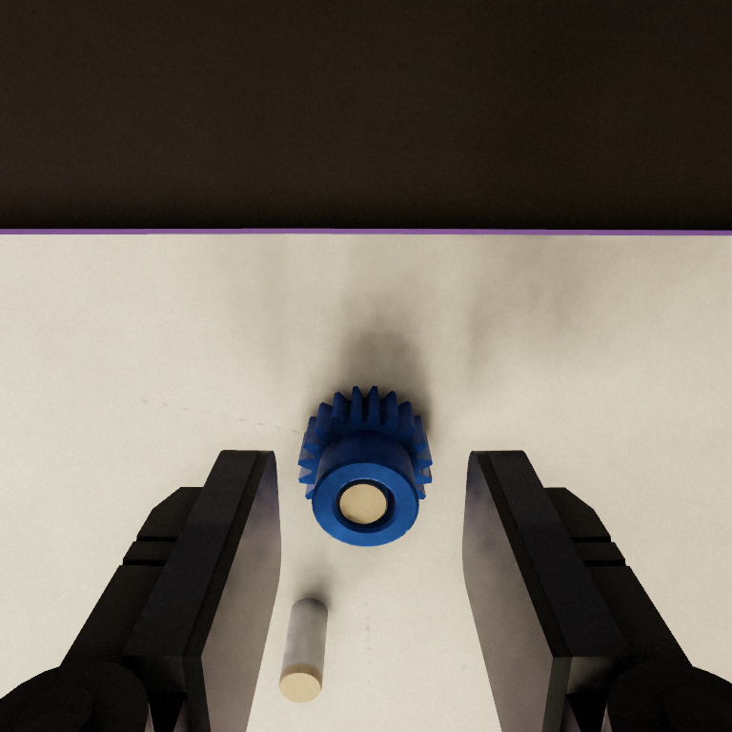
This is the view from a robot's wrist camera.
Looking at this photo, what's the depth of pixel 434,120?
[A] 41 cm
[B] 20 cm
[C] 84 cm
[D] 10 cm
D
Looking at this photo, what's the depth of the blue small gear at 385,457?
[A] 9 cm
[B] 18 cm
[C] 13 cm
A
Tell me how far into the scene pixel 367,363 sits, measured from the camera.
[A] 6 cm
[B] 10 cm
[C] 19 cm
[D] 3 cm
B
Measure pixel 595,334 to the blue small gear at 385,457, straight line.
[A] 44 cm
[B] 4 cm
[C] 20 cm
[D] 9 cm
B
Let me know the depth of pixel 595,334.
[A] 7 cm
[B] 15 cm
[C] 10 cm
C
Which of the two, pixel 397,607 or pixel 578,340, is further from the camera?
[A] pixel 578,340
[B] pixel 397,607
B
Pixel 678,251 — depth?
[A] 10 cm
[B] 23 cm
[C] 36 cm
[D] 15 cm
A
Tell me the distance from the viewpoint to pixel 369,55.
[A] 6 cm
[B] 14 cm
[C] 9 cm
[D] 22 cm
C
